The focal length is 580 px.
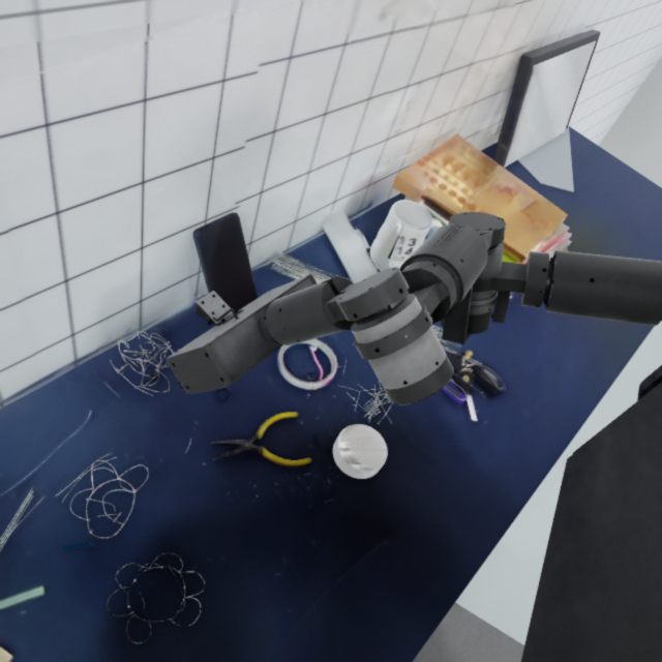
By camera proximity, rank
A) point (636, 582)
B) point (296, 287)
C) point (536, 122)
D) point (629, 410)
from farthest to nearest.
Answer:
point (536, 122) → point (296, 287) → point (629, 410) → point (636, 582)

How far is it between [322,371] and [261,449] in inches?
6.44

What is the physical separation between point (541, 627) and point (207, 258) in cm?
58.7

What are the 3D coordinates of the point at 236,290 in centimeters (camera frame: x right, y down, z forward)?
(-13.9, -6.0, 85.6)

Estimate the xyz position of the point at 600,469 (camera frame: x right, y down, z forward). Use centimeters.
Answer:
(22.6, 11.6, 48.8)

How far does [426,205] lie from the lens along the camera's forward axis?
1.050 meters

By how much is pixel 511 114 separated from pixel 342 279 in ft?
3.221

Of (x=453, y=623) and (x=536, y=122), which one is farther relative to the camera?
(x=536, y=122)

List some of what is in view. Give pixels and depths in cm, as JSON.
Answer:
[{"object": "white ring", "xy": [320, 345], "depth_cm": 88.9}, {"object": "small monitor", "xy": [552, 101], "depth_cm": 141.7}, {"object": "grey board", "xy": [557, 161], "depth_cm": 147.7}, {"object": "white round lid", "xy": [360, 460], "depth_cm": 76.0}, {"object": "white elongated slab", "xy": [355, 253], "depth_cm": 104.5}]

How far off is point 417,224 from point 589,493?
0.635m

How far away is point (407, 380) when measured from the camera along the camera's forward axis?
46.3cm

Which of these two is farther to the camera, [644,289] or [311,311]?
[644,289]

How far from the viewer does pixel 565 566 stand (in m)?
0.453

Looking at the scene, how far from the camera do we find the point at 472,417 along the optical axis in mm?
891

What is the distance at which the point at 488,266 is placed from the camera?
0.675 metres

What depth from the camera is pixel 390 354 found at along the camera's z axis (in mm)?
458

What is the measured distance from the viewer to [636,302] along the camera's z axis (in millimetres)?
637

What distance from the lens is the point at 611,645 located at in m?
0.345
